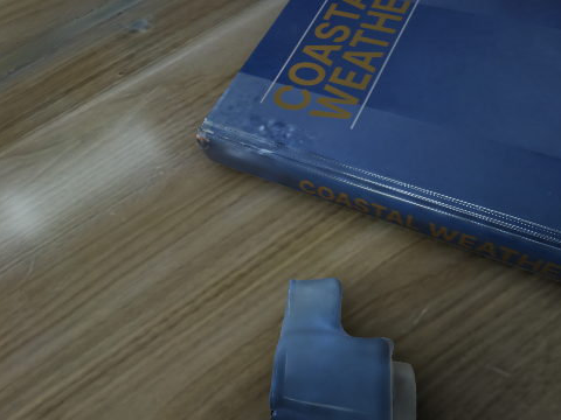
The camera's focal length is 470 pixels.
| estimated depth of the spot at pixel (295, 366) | 13.6 centimetres |
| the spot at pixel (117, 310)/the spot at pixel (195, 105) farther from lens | the spot at pixel (195, 105) |
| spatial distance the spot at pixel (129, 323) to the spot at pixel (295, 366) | 11.0 centimetres |
